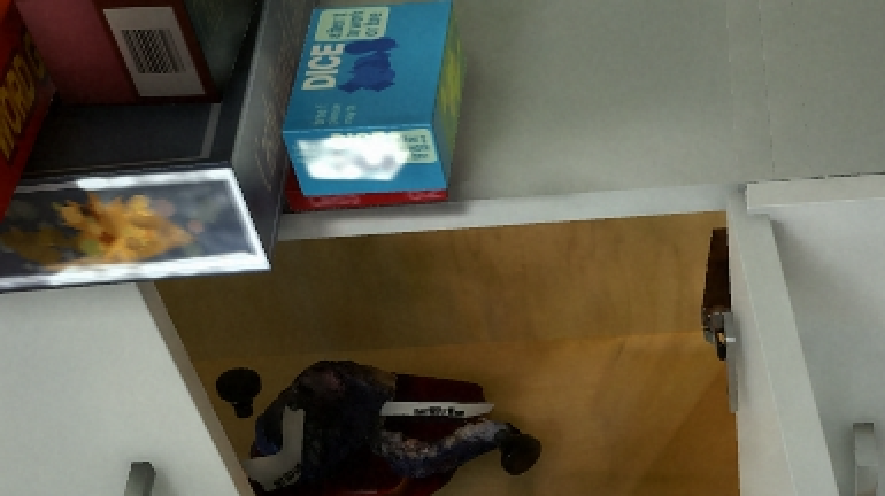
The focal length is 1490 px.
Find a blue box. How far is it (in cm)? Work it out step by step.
Location: (362, 63)
Opposite edges: (290, 102), (461, 94)
Apparent size = sqrt((461 - 290)^2 + (102 - 94)^2) = 171 px
Actual size: about 9.4 cm
Distance from the camera = focal length * actual size / apparent size = 1490 * 9.4 / 171 = 81.9 cm
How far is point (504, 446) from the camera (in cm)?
120.0
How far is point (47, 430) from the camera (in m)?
0.908
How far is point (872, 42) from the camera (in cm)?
82.7
